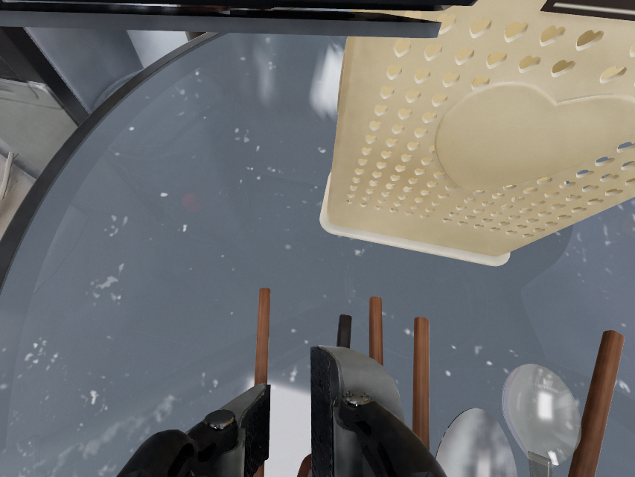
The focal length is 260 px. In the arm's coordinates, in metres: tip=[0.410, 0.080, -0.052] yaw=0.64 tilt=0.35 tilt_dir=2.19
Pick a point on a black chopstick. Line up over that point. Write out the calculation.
Black chopstick: at (341, 335)
Where the gripper would land: (291, 393)
Offset right in the picture ≈ 0.030 m
Offset up in the picture ≈ 0.030 m
Picture right, in the arm's axes = (cos(yaw), sin(yaw)) = (cos(0.64), sin(0.64)) = (0.802, 0.597)
Picture up, in the arm's axes = (-sin(yaw), cos(yaw)) = (-0.597, 0.802)
Move = offset right · picture right + offset up · picture up = 0.030 · (0.802, 0.597) + 0.030 · (-0.597, 0.802) = (0.006, 0.042) m
Target = tip + move = (0.410, 0.080) + (0.006, 0.042) = (0.416, 0.122) m
Distance to move = √(0.006² + 0.042²) = 0.042 m
Lined up before moving (within 0.02 m)? 0.042 ≥ 0.02, so no
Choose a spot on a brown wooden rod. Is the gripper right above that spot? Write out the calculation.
Brown wooden rod: at (263, 326)
Where the gripper would land: (291, 393)
Offset right in the picture ≈ -0.017 m
Offset up in the picture ≈ 0.035 m
Picture right, in the arm's axes = (cos(yaw), sin(yaw)) = (cos(0.64), sin(0.64)) = (0.802, 0.597)
Picture up, in the arm's axes = (-sin(yaw), cos(yaw)) = (-0.597, 0.802)
Move = offset right · picture right + offset up · picture up = -0.017 · (0.802, 0.597) + 0.035 · (-0.597, 0.802) = (-0.035, 0.018) m
Target = tip + move = (0.410, 0.080) + (-0.035, 0.018) = (0.375, 0.098) m
Distance to move = √((-0.035)² + 0.018²) = 0.039 m
Lined up (within 0.02 m)? 0.039 ≥ 0.02, so no
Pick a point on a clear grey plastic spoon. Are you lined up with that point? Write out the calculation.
Clear grey plastic spoon: at (537, 402)
Where the gripper would land: (291, 393)
Offset right in the picture ≈ 0.136 m
Offset up in the picture ≈ -0.004 m
Picture right, in the arm's axes = (cos(yaw), sin(yaw)) = (cos(0.64), sin(0.64)) = (0.802, 0.597)
Picture up, in the arm's axes = (-sin(yaw), cos(yaw)) = (-0.597, 0.802)
Move = offset right · picture right + offset up · picture up = 0.136 · (0.802, 0.597) + (-0.004) · (-0.597, 0.802) = (0.111, 0.078) m
Target = tip + move = (0.410, 0.080) + (0.111, 0.078) = (0.521, 0.158) m
Distance to move = √(0.111² + 0.078²) = 0.136 m
Lined up (within 0.02 m)? 0.136 ≥ 0.02, so no
